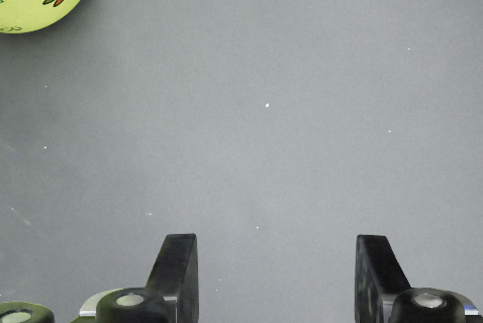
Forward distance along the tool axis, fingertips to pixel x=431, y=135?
18.5 centimetres
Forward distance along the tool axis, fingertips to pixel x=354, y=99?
18.9 centimetres
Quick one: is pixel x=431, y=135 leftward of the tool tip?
No
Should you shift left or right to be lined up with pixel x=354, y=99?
Right
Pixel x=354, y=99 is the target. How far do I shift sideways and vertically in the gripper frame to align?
Right 4.0 centimetres / up 1.4 centimetres
